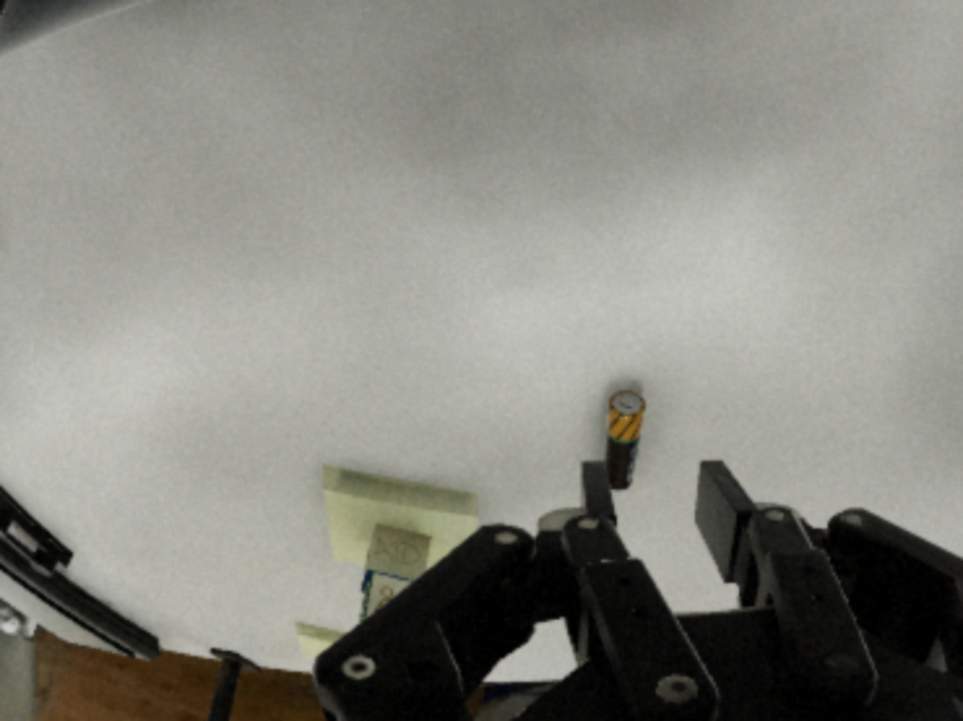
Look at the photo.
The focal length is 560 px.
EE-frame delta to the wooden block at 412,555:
left: 10.0 centimetres, down: 7.8 centimetres, forward: 8.2 centimetres
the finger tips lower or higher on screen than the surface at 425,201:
lower
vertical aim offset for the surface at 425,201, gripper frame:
up: 8.7 centimetres
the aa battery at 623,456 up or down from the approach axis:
down
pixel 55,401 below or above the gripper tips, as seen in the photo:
above
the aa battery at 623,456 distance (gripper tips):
5.8 centimetres
